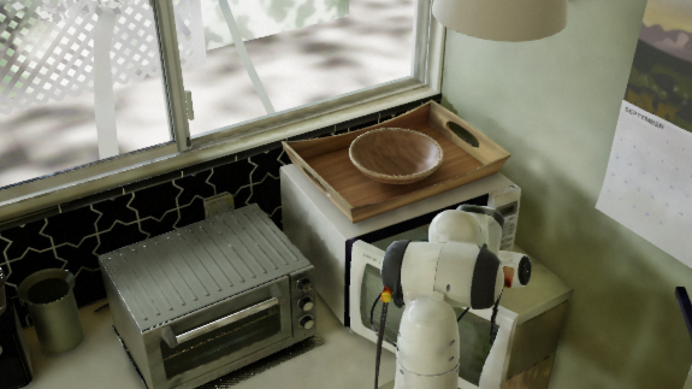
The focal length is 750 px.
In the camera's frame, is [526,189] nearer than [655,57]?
No

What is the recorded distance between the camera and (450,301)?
50.48 inches

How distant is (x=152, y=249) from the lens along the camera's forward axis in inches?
71.24

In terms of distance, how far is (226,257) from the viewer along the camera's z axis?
70.38 inches

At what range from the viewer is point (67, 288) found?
1.869m

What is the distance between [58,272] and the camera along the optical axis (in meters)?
1.864

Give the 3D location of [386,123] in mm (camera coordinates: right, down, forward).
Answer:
(118, -204, 2146)

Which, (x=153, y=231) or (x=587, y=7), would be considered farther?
(x=153, y=231)

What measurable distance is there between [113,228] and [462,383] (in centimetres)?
96.3

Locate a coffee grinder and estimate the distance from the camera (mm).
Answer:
[12,370], 1740 mm

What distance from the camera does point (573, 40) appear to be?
5.919ft

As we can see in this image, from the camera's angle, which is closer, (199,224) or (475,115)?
(199,224)

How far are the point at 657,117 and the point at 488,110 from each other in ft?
1.990

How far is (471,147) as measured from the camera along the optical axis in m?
2.073

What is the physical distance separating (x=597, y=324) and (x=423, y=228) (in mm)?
562

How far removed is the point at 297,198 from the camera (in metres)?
1.970

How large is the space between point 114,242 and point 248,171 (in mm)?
399

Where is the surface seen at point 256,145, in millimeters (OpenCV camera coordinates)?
(-245, -136, 2070)

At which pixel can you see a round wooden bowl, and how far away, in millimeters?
(409, 160), 2025 millimeters

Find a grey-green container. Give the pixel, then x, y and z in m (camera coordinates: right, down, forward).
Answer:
[57,332], at (-0.699, 0.336, 1.834)

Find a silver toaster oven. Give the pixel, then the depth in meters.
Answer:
(188, 345), 1.669 meters
